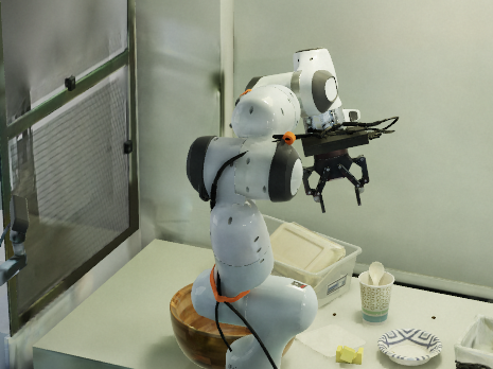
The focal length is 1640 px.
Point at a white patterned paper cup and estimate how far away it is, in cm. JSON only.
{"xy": [369, 297], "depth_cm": 397.7}
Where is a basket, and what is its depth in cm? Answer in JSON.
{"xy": [492, 355], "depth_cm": 372.4}
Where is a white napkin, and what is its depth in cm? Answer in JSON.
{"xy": [320, 343], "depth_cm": 392.7}
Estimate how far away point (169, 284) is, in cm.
418.4
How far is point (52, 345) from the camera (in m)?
3.883
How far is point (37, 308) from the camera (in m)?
3.957
